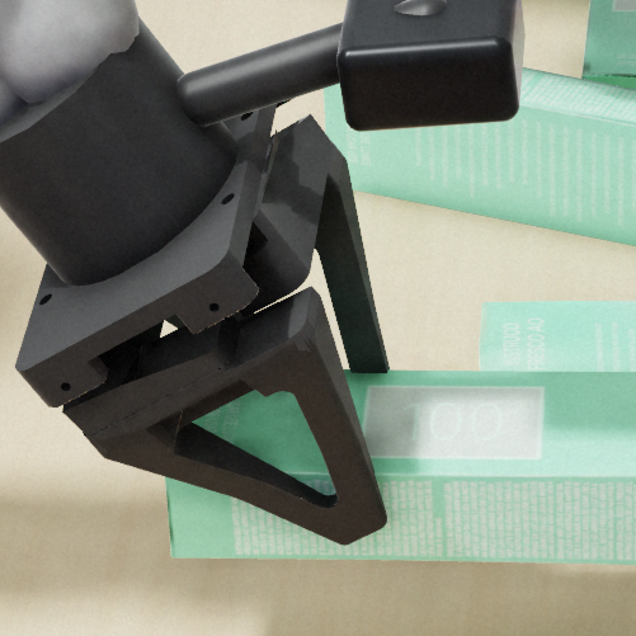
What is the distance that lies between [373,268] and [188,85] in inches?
10.88

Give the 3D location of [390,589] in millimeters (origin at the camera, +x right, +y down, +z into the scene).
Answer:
(21, 78, 847)

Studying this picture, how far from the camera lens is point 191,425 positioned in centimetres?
75.9

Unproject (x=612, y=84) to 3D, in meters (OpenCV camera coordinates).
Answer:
(0.103, -0.082, 1.041)

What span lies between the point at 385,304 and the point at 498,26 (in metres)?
0.285

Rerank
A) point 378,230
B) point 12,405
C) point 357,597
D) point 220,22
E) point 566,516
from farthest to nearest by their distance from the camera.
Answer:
point 220,22, point 378,230, point 12,405, point 357,597, point 566,516

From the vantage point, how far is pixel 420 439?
2.546 ft

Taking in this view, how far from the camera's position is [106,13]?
711mm

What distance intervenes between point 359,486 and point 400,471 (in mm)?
12

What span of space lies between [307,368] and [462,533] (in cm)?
7.8

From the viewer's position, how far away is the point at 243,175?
73.0 centimetres

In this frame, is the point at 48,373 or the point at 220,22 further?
the point at 220,22

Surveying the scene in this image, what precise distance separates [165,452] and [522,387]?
0.345 feet

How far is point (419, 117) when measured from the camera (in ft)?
2.316

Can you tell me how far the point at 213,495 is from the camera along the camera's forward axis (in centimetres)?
77.5

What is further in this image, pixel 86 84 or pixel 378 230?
pixel 378 230

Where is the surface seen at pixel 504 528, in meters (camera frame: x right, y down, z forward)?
(0.049, 0.055, 0.772)

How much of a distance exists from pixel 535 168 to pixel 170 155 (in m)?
0.299

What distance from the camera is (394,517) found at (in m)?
0.774

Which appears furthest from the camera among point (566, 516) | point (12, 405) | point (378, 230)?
point (378, 230)

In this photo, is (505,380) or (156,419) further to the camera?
(505,380)

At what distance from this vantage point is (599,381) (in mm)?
793

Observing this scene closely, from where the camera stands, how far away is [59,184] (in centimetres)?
71.8
